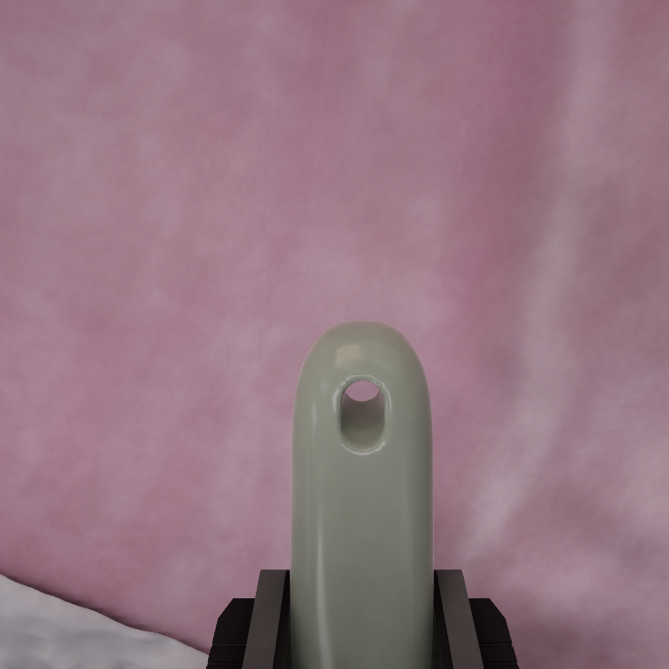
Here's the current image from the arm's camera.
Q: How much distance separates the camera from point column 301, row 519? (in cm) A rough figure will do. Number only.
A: 12
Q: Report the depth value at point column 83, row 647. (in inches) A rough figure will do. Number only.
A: 9
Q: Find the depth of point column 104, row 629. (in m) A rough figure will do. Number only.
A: 0.24
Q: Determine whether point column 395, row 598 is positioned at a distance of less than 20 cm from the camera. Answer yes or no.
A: Yes.
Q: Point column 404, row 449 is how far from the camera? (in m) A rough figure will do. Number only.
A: 0.11
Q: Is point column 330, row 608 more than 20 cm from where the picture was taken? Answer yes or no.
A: No.
